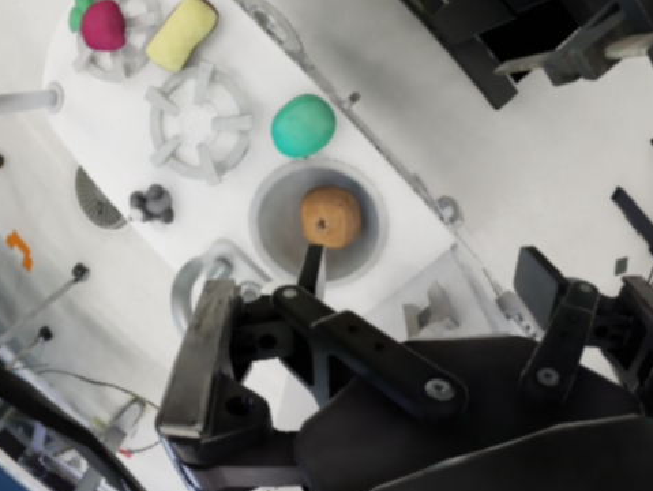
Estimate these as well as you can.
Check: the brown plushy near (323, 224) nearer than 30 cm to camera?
nope
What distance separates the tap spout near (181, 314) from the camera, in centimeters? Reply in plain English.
The range from the camera to the tap spout near (181, 314) is 31.4 cm.
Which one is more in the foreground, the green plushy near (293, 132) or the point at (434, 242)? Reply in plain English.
Of the green plushy near (293, 132) and the point at (434, 242), the lower depth value goes to the green plushy near (293, 132).
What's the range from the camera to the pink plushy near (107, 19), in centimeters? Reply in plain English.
The camera sees the pink plushy near (107, 19) at a depth of 30.3 cm.
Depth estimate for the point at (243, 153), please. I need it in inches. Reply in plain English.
In this image, the depth of the point at (243, 153) is roughly 15.7 in.
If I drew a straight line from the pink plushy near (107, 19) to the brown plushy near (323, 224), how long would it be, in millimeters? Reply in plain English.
A straight line from the pink plushy near (107, 19) to the brown plushy near (323, 224) would be 345 mm long.
